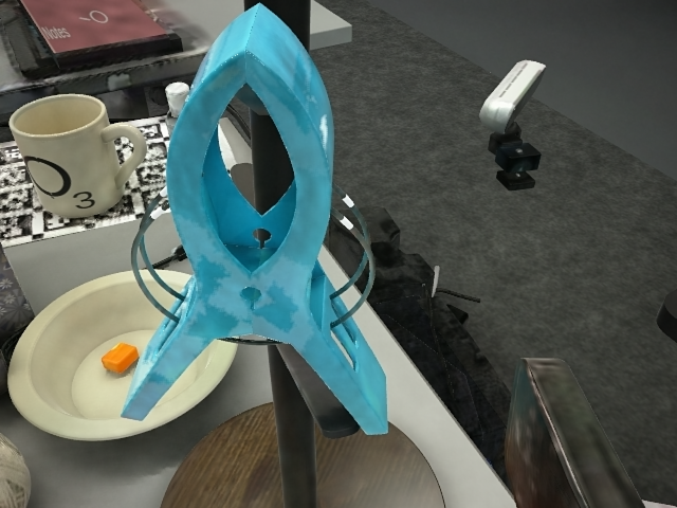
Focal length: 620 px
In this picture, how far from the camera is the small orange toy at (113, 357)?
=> 46.0 centimetres.
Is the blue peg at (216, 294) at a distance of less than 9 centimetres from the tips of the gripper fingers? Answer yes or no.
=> Yes.
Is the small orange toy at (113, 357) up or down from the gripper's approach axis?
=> Down.
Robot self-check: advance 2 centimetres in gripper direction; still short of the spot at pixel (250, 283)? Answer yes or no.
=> Yes.
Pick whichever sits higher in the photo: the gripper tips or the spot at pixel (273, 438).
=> The gripper tips.
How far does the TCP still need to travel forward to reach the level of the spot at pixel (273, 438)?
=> 22.1 centimetres.
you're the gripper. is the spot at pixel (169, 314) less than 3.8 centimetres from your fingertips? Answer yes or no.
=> No.
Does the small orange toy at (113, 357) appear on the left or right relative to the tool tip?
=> Left.
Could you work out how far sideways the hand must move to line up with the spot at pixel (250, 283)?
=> 0.5 centimetres left.
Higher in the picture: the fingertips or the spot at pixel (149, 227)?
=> The spot at pixel (149, 227).
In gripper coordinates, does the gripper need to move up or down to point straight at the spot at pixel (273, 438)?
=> Down.
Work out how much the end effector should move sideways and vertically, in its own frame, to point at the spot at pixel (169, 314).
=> 2.8 centimetres left and 1.9 centimetres down.
